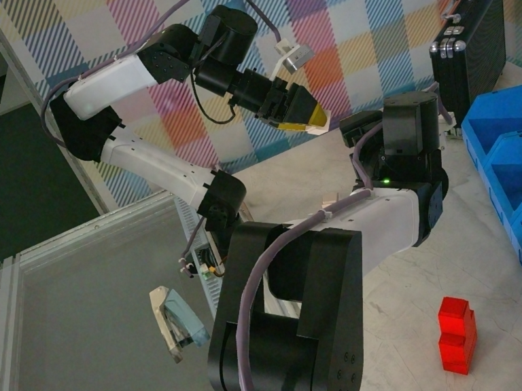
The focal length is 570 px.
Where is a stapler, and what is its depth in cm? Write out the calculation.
Location: (174, 307)
Edge pixels: (160, 330), (191, 310)
Apparent span = √((191 − 160)² + (330 − 310)²) = 37 px
True span ≈ 6.0 cm
Depth = focal length × true span ÷ apparent span = 570 × 6.0 ÷ 37 = 92.4 cm
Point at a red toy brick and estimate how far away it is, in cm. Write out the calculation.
Location: (459, 324)
Edge pixels: (451, 333), (458, 298)
Apparent span = √((458 − 451)² + (333 − 298)²) = 36 px
True span ≈ 4.7 cm
Depth = focal length × true span ÷ apparent span = 570 × 4.7 ÷ 36 = 74.4 cm
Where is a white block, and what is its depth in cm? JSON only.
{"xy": [309, 128], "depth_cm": 88.8}
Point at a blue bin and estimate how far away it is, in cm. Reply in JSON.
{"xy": [490, 112], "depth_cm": 107.8}
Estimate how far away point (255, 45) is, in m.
1.259
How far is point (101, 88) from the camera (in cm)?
92.1
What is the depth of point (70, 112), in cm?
95.2
